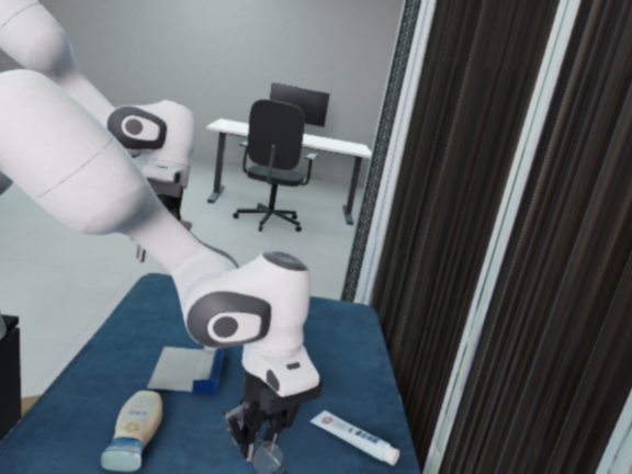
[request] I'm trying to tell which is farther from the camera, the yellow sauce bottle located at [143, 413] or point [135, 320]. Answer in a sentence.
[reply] Point [135, 320] is further away.
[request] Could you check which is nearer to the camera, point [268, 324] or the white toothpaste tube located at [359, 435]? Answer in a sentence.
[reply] Point [268, 324] is nearer.
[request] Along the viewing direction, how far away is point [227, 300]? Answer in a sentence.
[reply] That's 643 mm.
